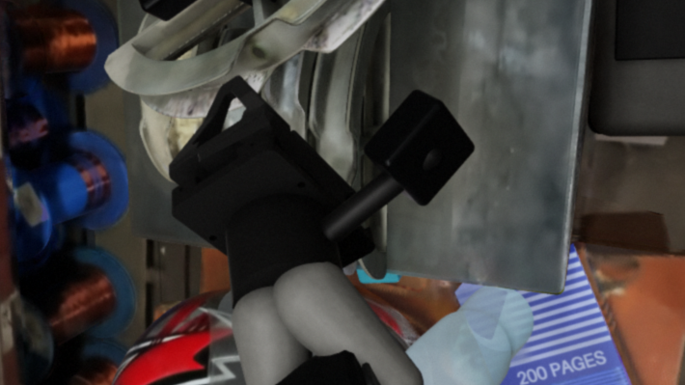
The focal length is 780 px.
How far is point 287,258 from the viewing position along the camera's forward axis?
36.2 centimetres

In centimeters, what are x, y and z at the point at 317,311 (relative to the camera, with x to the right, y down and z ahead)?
(-1.1, 5.4, 35.1)

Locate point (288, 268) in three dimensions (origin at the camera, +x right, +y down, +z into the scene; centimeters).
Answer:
(-2.5, 3.6, 36.4)

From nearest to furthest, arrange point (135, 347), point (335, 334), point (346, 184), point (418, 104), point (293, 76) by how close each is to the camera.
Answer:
point (335, 334) < point (418, 104) < point (346, 184) < point (293, 76) < point (135, 347)

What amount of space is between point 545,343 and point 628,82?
0.682m

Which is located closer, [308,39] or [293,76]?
[308,39]

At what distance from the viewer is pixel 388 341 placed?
352 millimetres

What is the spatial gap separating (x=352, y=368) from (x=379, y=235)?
0.412m

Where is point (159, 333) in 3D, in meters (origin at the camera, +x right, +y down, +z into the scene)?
(-0.184, 0.142, 0.778)

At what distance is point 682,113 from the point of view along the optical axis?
1.322 meters

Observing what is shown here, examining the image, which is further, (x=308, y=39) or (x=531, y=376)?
(x=531, y=376)

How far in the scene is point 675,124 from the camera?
133.2 centimetres

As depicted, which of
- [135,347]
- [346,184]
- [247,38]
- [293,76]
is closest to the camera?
[346,184]

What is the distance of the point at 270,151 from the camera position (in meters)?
0.371

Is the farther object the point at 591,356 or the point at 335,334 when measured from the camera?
the point at 591,356

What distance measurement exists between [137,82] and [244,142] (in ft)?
0.718

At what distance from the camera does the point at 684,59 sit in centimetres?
130.2

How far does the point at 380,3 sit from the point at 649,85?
962 mm

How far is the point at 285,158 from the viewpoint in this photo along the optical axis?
37.6 cm

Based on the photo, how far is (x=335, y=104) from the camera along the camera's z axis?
63.7 cm

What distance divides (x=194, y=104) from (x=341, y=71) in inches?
5.22

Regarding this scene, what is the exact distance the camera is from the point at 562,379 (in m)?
0.820

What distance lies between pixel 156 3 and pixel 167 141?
31.1 centimetres
